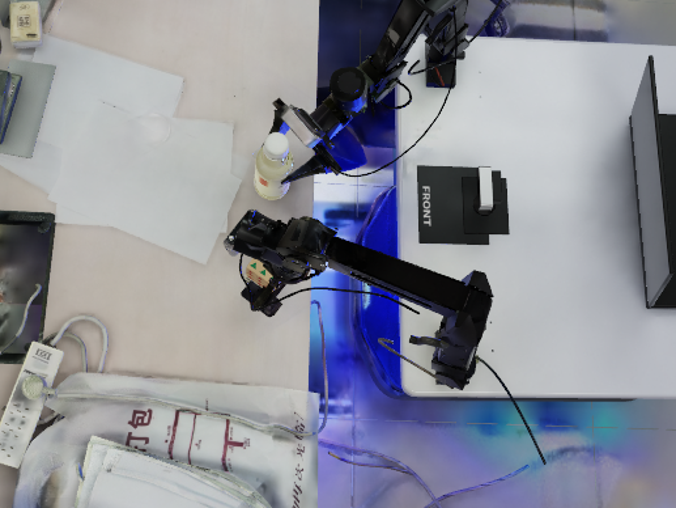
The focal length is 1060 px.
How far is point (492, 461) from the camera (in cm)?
256.7
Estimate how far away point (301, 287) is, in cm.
187.0
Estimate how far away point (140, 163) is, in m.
1.898
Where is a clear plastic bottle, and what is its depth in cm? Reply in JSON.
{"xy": [267, 187], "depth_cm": 183.8}
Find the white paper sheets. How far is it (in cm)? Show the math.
Pixel: (115, 139)
Endpoints: (40, 123), (239, 187)
Size in the image = √((239 - 40)² + (187 - 123)²) = 209 px
True size ≈ 37.1 cm
Distance = focal length × true size / size in the image = 1060 × 37.1 / 209 = 188.2 cm
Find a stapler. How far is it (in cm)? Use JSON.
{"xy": [1, 115], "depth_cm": 185.6}
